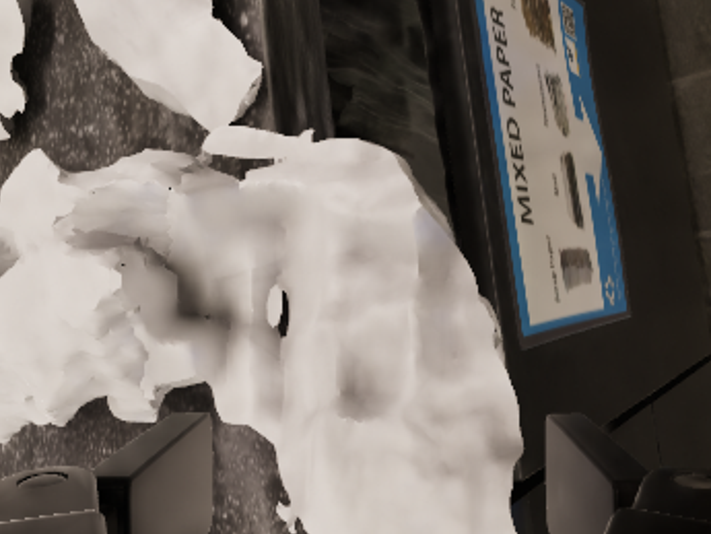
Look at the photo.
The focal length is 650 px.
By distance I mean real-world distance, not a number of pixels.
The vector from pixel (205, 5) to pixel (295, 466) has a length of 0.160 m.
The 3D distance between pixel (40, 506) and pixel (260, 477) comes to 0.176 m.
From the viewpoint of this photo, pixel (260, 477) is 0.241 m away.
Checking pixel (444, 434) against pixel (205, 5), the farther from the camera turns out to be pixel (205, 5).
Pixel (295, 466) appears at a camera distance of 0.202 m.
